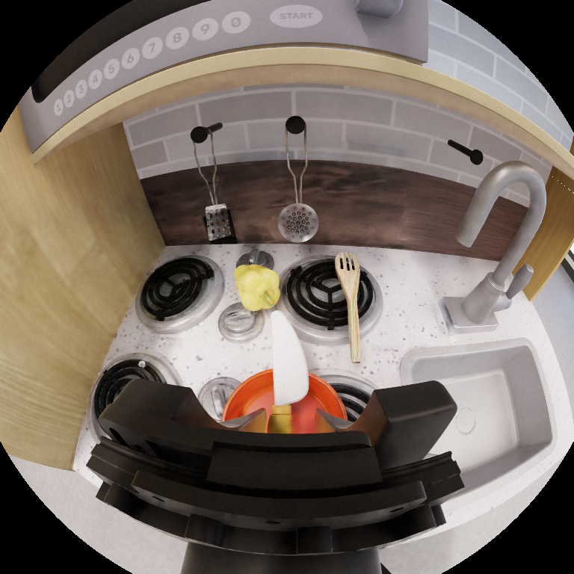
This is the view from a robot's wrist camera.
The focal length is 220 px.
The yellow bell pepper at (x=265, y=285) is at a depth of twenty-three centimetres.
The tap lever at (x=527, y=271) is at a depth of sixteen centimetres.
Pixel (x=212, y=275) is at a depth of twenty-nine centimetres.
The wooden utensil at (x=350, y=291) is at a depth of twenty-five centimetres.
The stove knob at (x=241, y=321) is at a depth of twenty-four centimetres.
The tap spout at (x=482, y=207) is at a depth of twelve centimetres.
